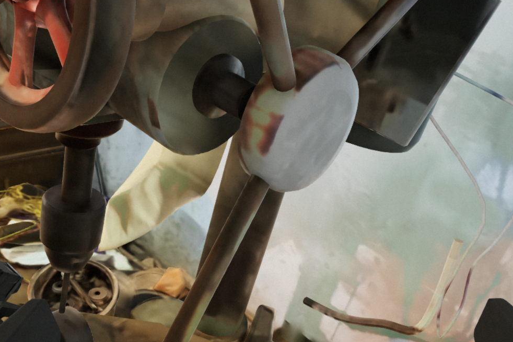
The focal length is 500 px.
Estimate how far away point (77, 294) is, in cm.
115.6
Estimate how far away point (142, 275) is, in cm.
147.4
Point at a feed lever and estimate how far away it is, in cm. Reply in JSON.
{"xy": [283, 109], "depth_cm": 28.7}
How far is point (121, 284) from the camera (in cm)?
137.7
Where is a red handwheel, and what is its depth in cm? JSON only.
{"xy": [101, 8], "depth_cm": 18.5}
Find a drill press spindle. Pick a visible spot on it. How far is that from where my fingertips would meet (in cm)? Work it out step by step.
Where the fingertips would meet: pixel (267, 314), depth ≈ 11.5 cm
Drill press spindle: pixel (79, 238), depth ≈ 42.7 cm
Forward = object depth - fingertip depth = 42.7 - 11.5 = 31.2 cm
Right of the fingertips ≈ -16.2 cm
Down from the fingertips ≈ 0.4 cm
Distance = sqrt(forward^2 + right^2 + down^2) = sqrt(31.2^2 + (-16.2)^2 + 0.4^2) = 35.2 cm
